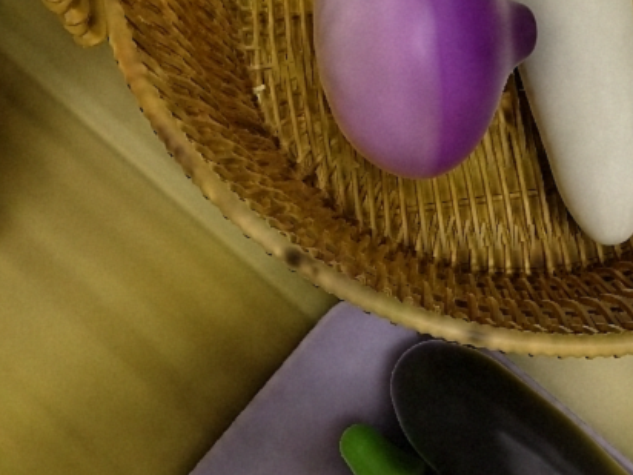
Operator: How far from the camera would you say the purple onion @ (386, 62) is (inches)? Return JSON.
Robot: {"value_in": 6.0}
Operator: Depth estimate for the spot at (11, 183), please. In inches, please. Return JSON.
Robot: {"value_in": 10.2}
Operator: farther from camera: the spot at (117, 100) or the spot at (311, 257)? Return JSON.
Robot: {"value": "spot at (117, 100)"}
Operator: the depth at the spot at (89, 237) (inches)? Return JSON.
Robot: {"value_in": 9.9}
Operator: Where along the depth axis is the spot at (172, 262), counting from the camera (inches)? Return JSON.
Robot: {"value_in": 9.7}
Operator: Along the viewing direction, how far away is the spot at (112, 306) (inches)? Return JSON.
Robot: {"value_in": 9.7}
Operator: From this vantage point, how far off is the spot at (148, 300) (inches)? Return JSON.
Robot: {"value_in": 9.7}
